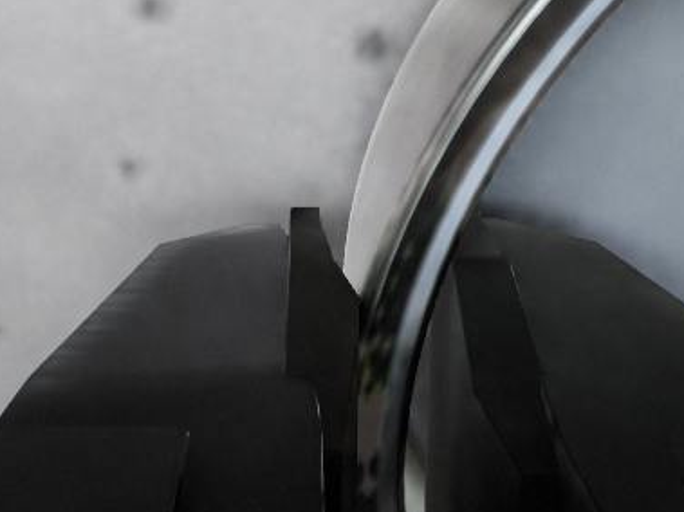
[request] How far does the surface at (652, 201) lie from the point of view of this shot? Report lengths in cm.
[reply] 11.6 centimetres.
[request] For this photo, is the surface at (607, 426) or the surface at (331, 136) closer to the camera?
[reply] The surface at (607, 426).
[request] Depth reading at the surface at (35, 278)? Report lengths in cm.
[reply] 12.1 centimetres.
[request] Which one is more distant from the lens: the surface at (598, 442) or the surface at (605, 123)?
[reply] The surface at (605, 123).
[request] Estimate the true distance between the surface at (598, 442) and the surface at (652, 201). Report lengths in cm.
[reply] 5.6 centimetres.
